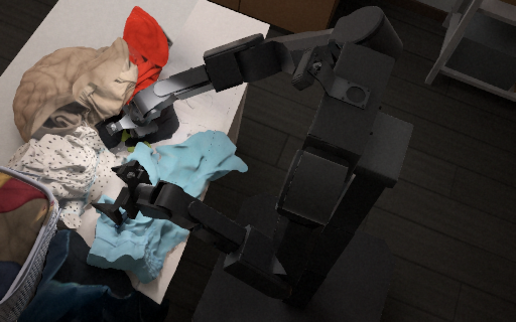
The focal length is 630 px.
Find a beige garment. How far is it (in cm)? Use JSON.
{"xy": [52, 89], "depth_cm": 172.8}
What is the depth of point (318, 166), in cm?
118.1
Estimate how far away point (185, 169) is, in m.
1.827
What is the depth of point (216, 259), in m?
2.503
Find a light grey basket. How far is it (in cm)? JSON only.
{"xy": [12, 304], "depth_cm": 146.4}
